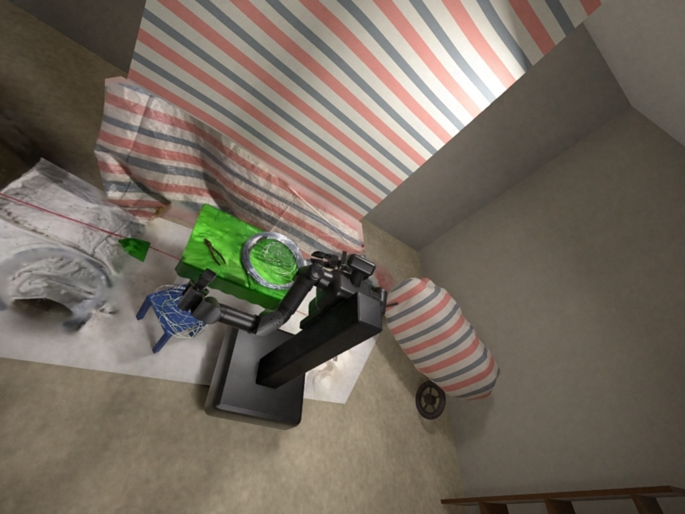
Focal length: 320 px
Prompt: how far away is the green cloth @ (232, 273) from the camera in this shot
Round it.
Response: The depth is 1.9m.

Prompt: Report the depth value at the point at (225, 224). Round it.
Response: I'd estimate 2.0m.

Prompt: How far does the point at (451, 332) lie from the point of view of this shot? Round it.
Response: Depth: 2.6m.

